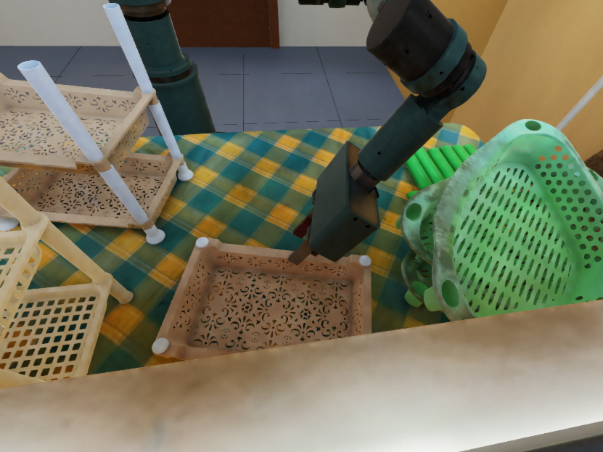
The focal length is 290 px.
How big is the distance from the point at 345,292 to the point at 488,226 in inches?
9.25

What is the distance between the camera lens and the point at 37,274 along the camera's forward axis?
0.486 m

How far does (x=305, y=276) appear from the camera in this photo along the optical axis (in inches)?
18.92

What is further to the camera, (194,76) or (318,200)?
(194,76)

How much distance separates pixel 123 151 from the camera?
1.437 ft

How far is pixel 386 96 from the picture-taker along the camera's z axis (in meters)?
2.015

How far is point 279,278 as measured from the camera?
478 millimetres

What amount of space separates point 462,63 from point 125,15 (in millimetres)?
779

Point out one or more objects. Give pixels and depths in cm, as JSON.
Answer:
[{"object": "beige basket rack", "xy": [46, 157], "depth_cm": 39.1}, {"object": "white tube", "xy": [62, 107], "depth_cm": 31.8}, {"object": "green corner basket", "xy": [448, 217], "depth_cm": 36.3}]

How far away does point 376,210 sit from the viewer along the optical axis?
319 mm

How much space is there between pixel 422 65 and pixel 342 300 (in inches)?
13.40

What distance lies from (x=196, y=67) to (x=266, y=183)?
0.444 m

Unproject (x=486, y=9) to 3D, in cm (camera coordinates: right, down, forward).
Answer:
(79.0, -92.2, 117.7)

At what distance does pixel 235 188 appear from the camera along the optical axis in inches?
23.51

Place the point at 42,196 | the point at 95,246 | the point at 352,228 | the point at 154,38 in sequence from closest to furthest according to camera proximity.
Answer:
the point at 352,228, the point at 95,246, the point at 42,196, the point at 154,38

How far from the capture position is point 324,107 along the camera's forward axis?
191.1cm

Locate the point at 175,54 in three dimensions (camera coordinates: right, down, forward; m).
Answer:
(-0.307, -0.423, 0.742)

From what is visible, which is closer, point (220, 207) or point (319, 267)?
point (319, 267)
